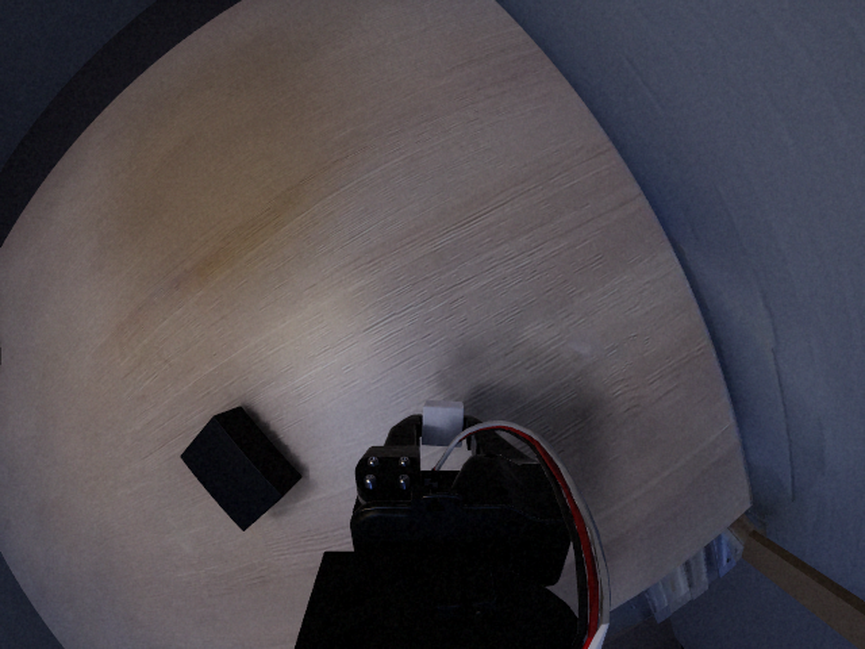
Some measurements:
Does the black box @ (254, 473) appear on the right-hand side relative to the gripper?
No

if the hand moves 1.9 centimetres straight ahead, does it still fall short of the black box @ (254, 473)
No

